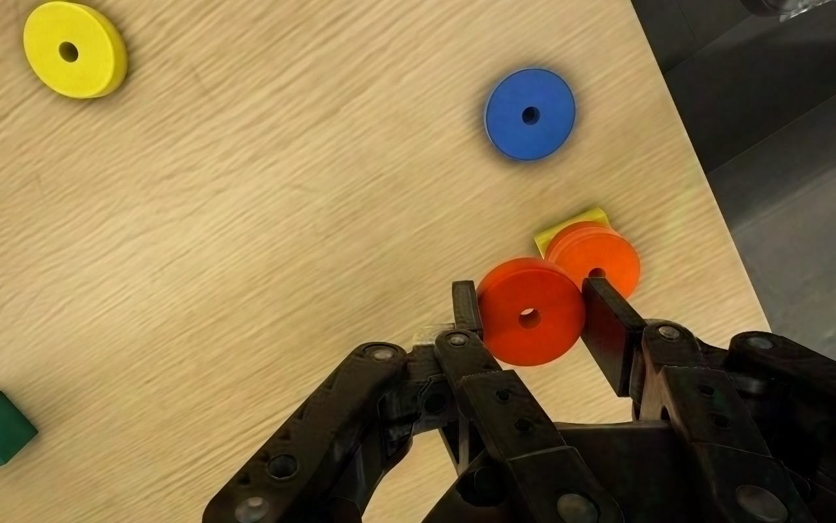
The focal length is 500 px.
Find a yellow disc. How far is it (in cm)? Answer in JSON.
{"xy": [106, 61], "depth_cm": 20.0}
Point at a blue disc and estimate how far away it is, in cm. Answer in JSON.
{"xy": [555, 119], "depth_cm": 20.6}
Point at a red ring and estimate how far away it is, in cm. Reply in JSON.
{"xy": [530, 281], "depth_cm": 15.7}
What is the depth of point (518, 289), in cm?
15.8
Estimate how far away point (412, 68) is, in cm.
21.0
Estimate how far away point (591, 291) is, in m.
0.156
